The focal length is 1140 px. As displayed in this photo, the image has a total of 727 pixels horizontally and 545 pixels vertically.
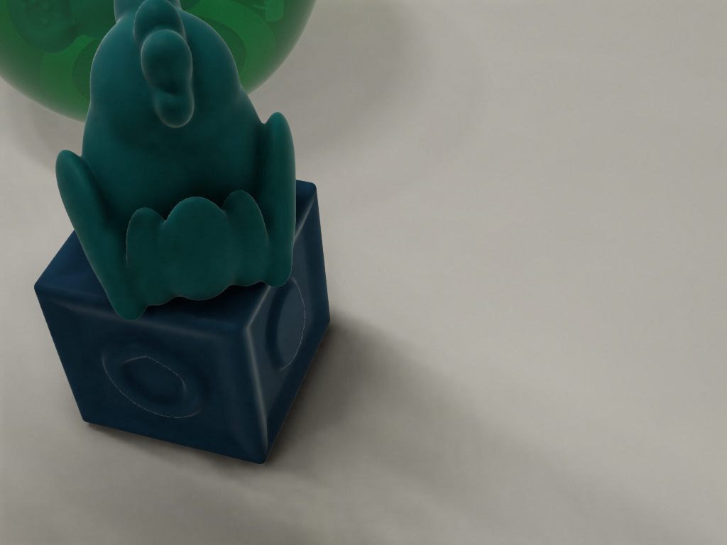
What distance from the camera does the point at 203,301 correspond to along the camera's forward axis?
0.269 m

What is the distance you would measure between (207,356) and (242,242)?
0.034m

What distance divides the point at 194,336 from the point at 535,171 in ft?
0.504

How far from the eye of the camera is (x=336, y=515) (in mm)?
288

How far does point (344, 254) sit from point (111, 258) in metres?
0.111

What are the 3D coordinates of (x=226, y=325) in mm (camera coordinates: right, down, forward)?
(-31, 12, 262)

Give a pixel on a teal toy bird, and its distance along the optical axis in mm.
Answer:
(161, 202), 253 mm

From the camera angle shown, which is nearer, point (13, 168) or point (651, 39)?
point (13, 168)

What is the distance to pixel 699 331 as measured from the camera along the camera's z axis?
0.326 meters

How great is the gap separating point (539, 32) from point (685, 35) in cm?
5.5

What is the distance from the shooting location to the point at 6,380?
32.5cm

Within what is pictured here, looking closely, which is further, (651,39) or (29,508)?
(651,39)

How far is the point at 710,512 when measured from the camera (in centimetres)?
28.4

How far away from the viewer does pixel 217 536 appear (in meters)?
0.286

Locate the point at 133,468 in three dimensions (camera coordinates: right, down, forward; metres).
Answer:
(-0.061, 0.052, 0.302)

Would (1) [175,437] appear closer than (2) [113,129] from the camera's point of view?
No

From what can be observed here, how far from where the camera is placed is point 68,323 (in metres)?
0.282

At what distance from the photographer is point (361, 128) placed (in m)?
0.399
